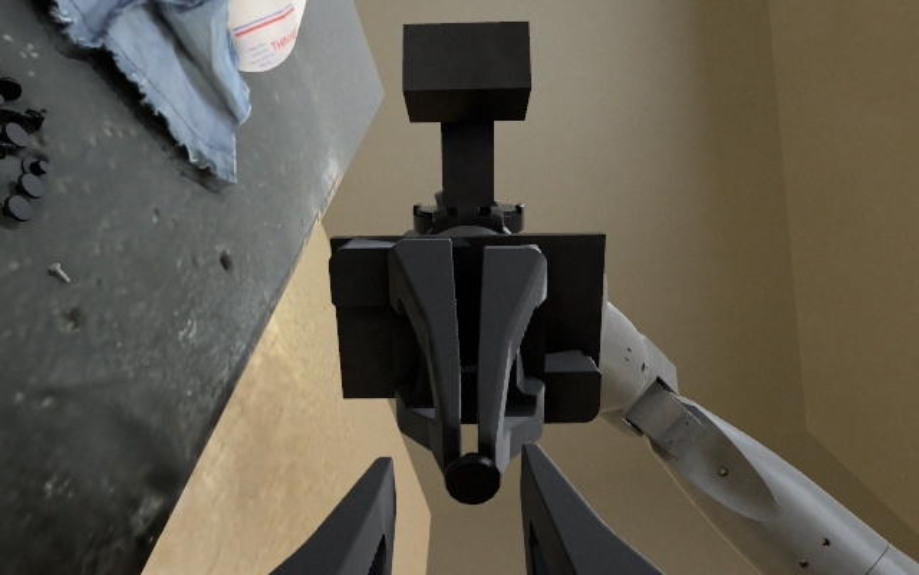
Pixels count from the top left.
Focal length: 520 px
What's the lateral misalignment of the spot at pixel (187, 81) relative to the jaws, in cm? 19.0 cm to the left.
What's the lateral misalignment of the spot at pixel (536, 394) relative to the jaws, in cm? 2.5 cm to the right.
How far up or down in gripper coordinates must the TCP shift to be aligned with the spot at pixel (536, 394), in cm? 2.1 cm down.
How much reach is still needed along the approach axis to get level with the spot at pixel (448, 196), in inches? 4.6 in.
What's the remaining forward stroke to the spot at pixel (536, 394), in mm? 55 mm.
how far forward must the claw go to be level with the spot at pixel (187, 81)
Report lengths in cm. 30.5 cm.
